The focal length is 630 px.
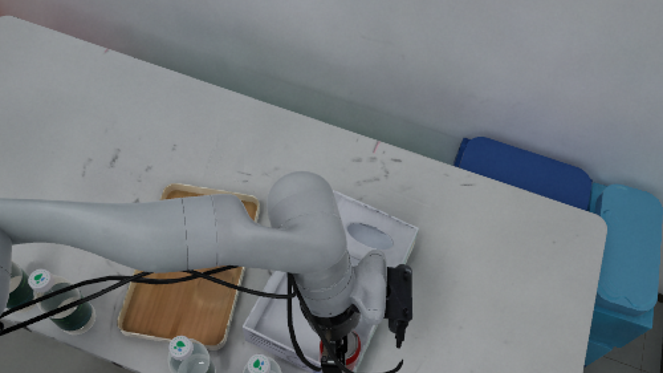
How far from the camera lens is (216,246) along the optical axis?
591 mm

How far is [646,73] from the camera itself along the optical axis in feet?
3.614

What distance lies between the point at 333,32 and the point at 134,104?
17.52 inches

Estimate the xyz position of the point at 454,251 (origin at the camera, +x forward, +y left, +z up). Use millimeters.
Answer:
(1205, -236, -125)

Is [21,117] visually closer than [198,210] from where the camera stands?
No

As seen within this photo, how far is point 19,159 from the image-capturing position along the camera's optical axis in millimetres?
1273

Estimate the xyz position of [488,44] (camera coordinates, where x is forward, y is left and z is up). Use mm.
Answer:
(1186, -299, 270)

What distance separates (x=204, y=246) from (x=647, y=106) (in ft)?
3.085

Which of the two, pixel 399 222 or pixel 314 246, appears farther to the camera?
pixel 399 222

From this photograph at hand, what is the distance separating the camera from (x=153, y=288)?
114.6 centimetres

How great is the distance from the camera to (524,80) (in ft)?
4.027

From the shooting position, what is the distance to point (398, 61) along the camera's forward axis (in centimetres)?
132.0

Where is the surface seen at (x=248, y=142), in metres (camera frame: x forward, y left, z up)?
(1.312, 0.170, 0.091)

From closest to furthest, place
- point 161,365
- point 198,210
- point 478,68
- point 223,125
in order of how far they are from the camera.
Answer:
point 198,210 → point 161,365 → point 478,68 → point 223,125

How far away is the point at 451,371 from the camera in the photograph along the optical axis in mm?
1093

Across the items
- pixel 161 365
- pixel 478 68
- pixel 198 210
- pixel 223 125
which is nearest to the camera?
pixel 198 210

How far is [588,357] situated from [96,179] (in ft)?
3.769

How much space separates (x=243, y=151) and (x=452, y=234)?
0.455m

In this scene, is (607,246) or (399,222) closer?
(399,222)

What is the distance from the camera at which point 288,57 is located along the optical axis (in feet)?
4.750

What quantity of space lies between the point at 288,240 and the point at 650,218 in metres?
1.014

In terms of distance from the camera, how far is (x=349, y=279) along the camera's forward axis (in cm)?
73.7

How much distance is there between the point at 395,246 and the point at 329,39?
1.601ft
